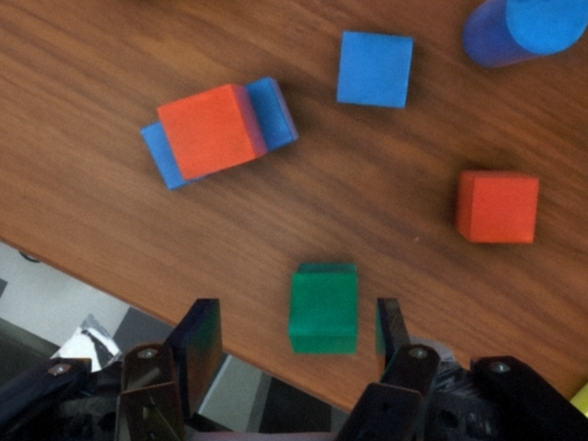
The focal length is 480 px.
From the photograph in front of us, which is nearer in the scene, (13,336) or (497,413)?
(497,413)

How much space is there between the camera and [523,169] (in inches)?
9.03

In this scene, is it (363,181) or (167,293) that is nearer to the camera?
(363,181)

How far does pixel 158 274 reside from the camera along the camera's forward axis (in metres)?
0.260

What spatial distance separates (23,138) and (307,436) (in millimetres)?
220

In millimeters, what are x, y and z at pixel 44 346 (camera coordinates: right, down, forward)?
(-162, 82, 336)

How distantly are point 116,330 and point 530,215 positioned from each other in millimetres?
1062

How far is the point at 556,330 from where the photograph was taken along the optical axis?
24.7cm

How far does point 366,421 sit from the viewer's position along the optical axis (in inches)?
3.50

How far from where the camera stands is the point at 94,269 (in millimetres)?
263

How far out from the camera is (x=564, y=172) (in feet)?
0.747

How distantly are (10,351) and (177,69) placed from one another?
221 millimetres

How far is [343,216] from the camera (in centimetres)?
24.4

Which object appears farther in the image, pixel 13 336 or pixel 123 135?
pixel 13 336

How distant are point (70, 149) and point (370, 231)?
0.506 feet

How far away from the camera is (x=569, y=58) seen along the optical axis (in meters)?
0.215

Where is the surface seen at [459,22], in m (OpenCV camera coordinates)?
(0.077, -0.092, 0.217)
